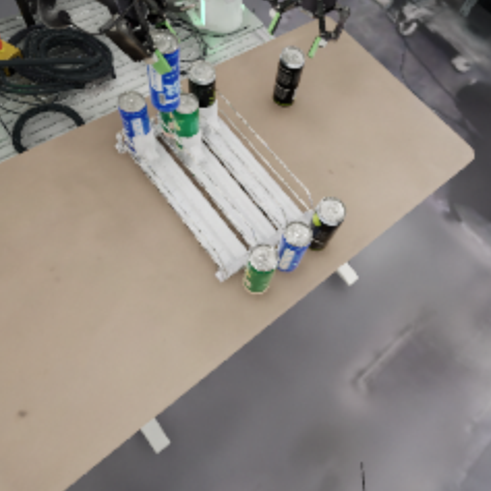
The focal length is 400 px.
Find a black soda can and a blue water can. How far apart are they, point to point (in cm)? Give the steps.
Black soda can: pixel (286, 98), depth: about 96.4 cm
Blue water can: pixel (164, 100), depth: about 69.6 cm
Offset in the image plane: about 23.7 cm
Depth offset = 96.4 - 69.6 = 26.8 cm
Total distance = sqrt(offset in the image plane^2 + depth offset^2) = sqrt(23.7^2 + 26.8^2) = 35.8 cm
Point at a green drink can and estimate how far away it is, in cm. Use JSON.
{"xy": [268, 262], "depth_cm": 68.5}
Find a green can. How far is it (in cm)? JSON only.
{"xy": [187, 117], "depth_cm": 77.7}
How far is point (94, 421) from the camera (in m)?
0.66
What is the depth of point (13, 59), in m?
1.04
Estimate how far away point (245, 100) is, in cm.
98.8
